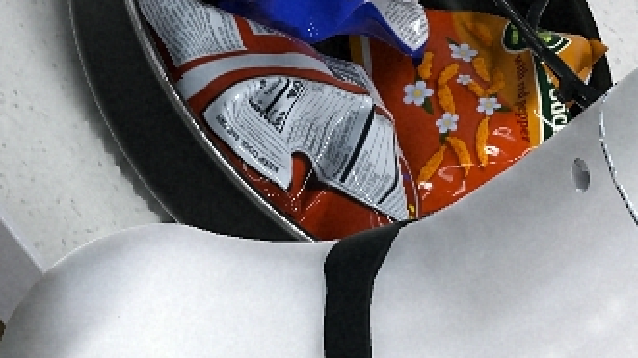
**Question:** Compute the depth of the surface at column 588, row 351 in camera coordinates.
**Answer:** Roughly 1.73 meters from the viewpoint.

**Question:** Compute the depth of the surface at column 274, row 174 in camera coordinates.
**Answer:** Roughly 2.30 meters from the viewpoint.

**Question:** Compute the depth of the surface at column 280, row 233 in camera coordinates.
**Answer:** Roughly 2.28 meters from the viewpoint.

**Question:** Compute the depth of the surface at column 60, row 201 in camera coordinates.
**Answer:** Roughly 2.28 meters from the viewpoint.

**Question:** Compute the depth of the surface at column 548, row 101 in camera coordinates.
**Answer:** Roughly 2.39 meters from the viewpoint.

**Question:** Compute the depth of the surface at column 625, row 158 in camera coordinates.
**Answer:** Roughly 1.73 meters from the viewpoint.

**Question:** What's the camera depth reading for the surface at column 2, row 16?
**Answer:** Maybe 2.31 meters.

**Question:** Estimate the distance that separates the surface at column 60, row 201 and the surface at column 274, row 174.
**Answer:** I get 0.09 meters.

